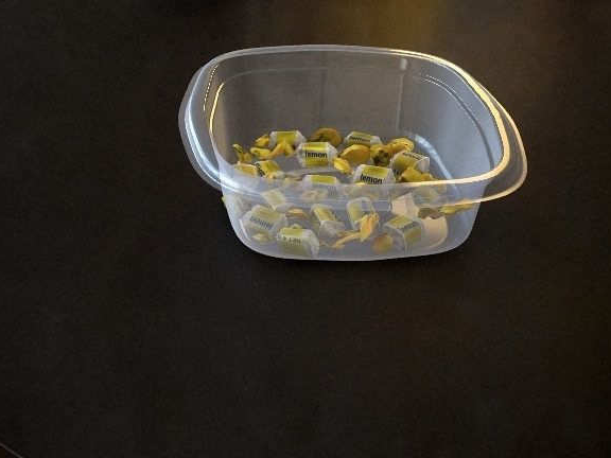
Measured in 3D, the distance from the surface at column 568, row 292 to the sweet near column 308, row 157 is 16.7 centimetres.
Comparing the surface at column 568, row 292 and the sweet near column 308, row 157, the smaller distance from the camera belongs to the surface at column 568, row 292.
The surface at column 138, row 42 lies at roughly 67.1 centimetres from the camera.
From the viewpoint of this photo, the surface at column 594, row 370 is 38.9 centimetres away.
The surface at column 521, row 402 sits 37.1 centimetres from the camera.
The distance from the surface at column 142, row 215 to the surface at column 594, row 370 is 24.4 centimetres.
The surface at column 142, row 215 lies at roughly 47.4 centimetres from the camera.
